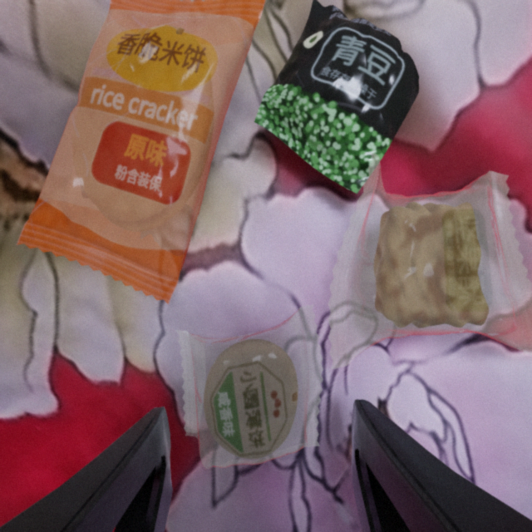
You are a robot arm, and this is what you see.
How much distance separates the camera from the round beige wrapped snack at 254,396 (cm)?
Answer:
about 10.1 cm
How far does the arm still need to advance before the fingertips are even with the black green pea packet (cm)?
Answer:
about 4.6 cm
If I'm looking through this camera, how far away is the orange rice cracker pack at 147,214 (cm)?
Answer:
about 10.1 cm
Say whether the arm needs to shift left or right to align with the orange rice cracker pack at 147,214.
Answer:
left
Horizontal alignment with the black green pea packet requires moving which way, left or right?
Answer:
right
